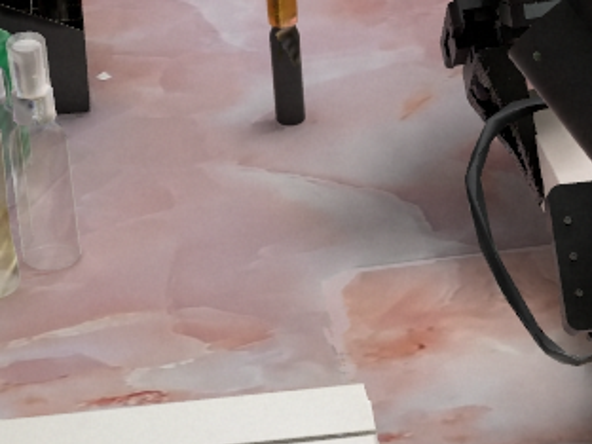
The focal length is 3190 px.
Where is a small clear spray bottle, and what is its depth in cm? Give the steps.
Position in the image: (50, 249)
Edge pixels: (24, 32), (53, 269)
Apparent size = sqrt((53 - 24)**2 + (269 - 32)**2) = 239 px
True size ~ 12.3 cm
Depth = focal length * true size / apparent size = 3190 * 12.3 / 239 = 164.2 cm
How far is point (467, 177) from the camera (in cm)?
136.3
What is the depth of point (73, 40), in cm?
173.9
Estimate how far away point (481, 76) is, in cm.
158.3
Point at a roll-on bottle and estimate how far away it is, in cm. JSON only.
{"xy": [281, 63], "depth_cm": 171.9}
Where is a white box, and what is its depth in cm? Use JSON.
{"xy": [283, 408], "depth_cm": 131.6}
